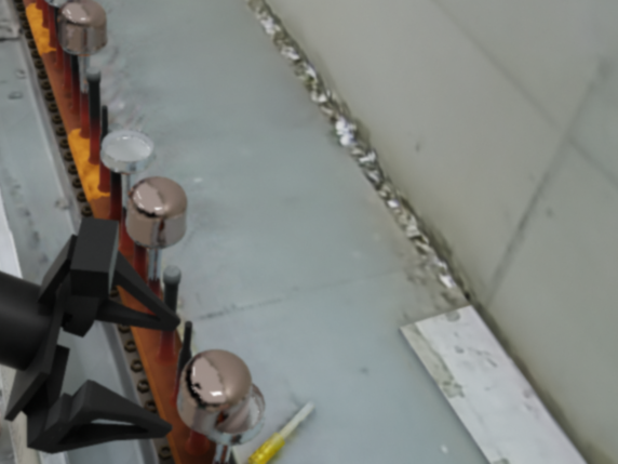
In terms of depth, which comes first from the camera: the surface at <268, 448> or the surface at <11, 304>?
=> The surface at <11, 304>
In terms of depth, which comes first from the camera: the surface at <138, 197> or the surface at <59, 117>?
=> The surface at <138, 197>
In terms of depth, which comes first from the camera: the shiny copper cap seen at <211, 399> or the surface at <156, 208>?
=> The shiny copper cap seen at <211, 399>
In terms of depth, which comes first from the camera: the surface at <148, 247> or the white strip seen at <506, 425>?
=> The surface at <148, 247>
Check whether the distance from the camera to the surface at <418, 346> is below 640 millimetres. True or false?
=> False
